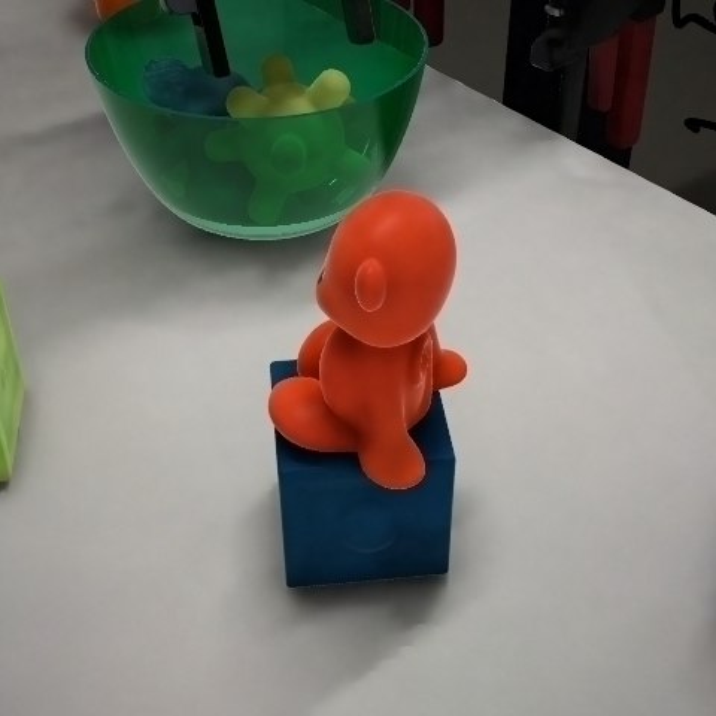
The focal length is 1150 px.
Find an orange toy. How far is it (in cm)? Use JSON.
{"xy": [404, 267], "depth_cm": 30.8}
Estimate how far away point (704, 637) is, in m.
0.362
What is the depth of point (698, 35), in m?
2.213
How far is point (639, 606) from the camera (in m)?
0.372
